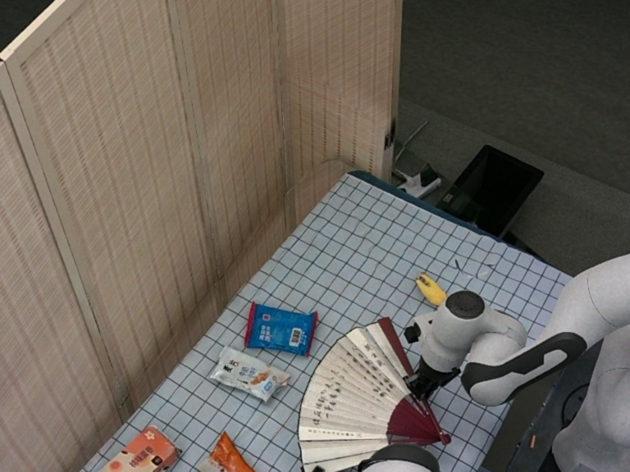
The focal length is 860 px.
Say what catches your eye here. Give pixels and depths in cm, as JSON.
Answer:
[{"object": "blue snack bag", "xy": [269, 330], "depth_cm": 207.6}, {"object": "yellow rubber chicken", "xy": [426, 288], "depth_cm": 215.2}, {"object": "white snack bag", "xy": [245, 369], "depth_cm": 200.9}, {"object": "folding paper fan", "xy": [335, 382], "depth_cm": 184.7}]

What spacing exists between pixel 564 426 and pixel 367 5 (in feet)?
4.30

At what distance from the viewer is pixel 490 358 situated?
5.064 ft

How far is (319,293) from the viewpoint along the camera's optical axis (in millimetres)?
2180

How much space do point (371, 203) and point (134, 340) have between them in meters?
0.74

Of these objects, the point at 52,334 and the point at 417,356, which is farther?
the point at 417,356

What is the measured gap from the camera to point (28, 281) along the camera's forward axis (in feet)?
5.13

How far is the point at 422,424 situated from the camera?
1810 millimetres

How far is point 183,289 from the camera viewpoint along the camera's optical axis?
7.438ft

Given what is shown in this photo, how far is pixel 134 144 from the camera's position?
69.40 inches

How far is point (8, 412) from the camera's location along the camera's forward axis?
165.0cm

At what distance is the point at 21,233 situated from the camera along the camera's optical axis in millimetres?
1496

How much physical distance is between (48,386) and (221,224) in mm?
758

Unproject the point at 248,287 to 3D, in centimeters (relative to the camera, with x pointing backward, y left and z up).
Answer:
(-218.7, 17.0, -13.1)

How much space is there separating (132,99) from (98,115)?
0.11 meters

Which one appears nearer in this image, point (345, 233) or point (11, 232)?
point (11, 232)

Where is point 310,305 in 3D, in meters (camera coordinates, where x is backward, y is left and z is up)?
(-2.157, 0.011, -0.174)

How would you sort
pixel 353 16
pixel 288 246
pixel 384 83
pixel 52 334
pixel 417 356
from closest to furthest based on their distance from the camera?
pixel 52 334 → pixel 417 356 → pixel 288 246 → pixel 353 16 → pixel 384 83
